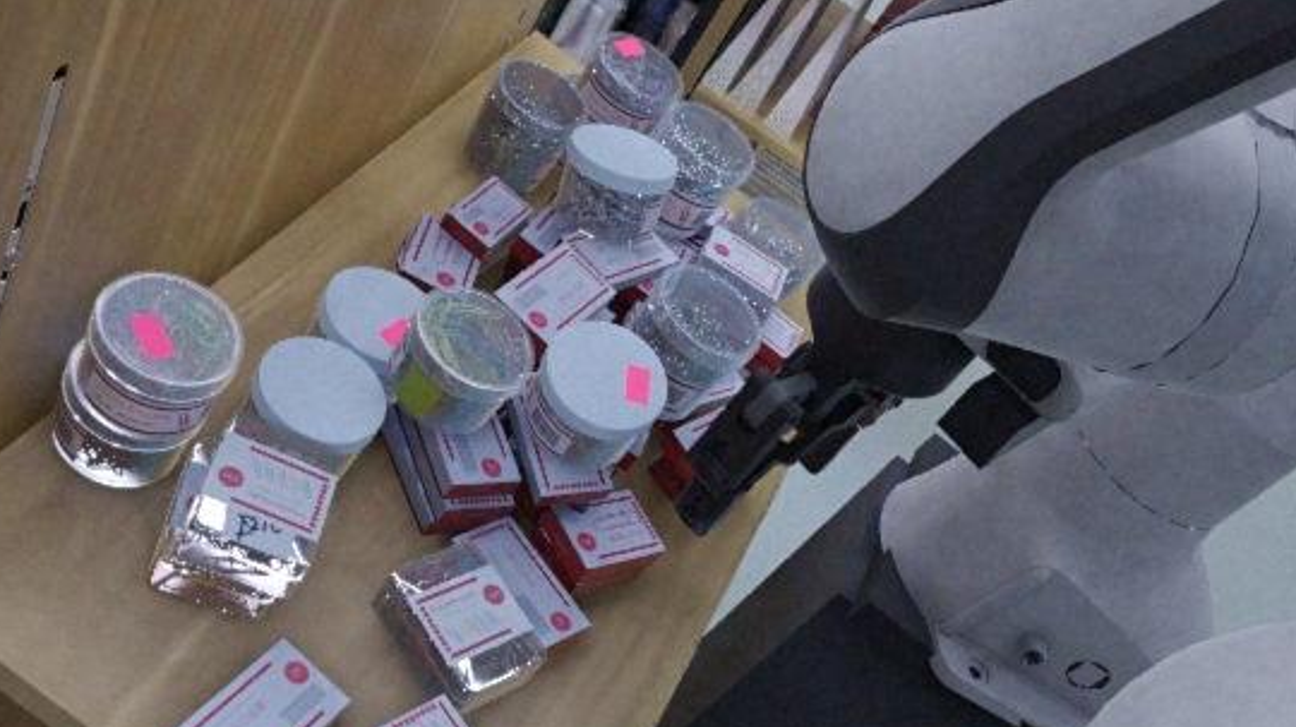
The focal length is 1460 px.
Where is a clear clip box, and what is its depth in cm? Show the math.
Location: (255, 577)
Edge pixels: (177, 537), (288, 594)
Span in pixels = sqrt((288 - 177)**2 + (594 - 537)**2) = 125 px
Actual span ~ 5.0 cm
Distance = focal length * actual span / span in pixels = 1460 * 5.0 / 125 = 58.4 cm
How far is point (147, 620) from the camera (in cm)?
59.4
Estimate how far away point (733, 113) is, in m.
2.20
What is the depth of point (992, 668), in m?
0.80
